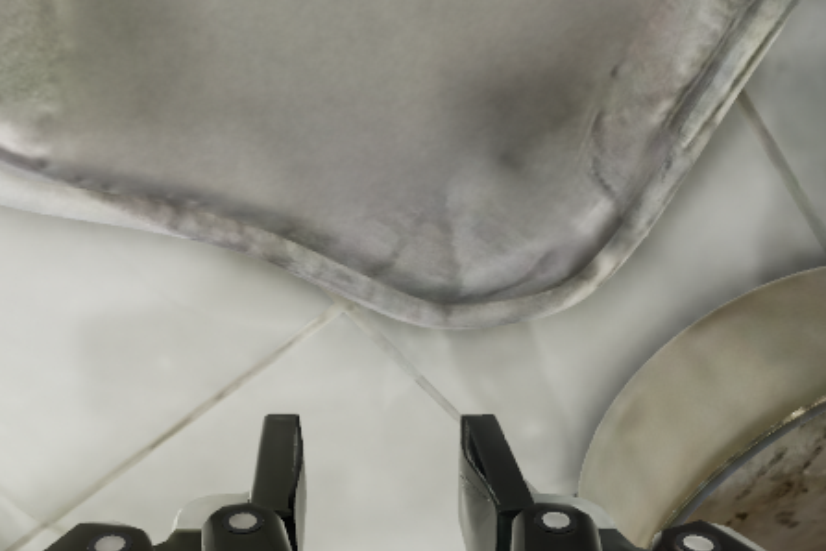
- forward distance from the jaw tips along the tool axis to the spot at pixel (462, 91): 59 millimetres
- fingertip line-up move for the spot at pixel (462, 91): right by 22 millimetres / up by 64 millimetres
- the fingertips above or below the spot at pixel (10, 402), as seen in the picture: below
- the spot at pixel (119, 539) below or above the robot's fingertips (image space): below
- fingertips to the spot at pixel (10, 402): 122 millimetres
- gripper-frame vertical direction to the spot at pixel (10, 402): down
